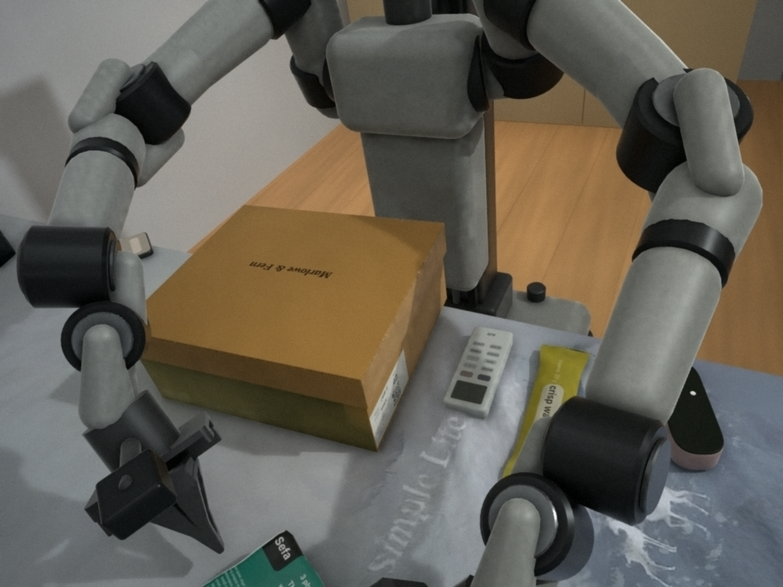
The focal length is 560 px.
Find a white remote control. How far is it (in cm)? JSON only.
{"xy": [474, 369], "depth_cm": 61.2}
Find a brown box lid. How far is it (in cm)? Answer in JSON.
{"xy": [243, 305], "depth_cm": 59.3}
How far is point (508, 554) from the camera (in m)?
0.312
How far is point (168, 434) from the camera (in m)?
0.443
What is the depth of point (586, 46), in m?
0.496
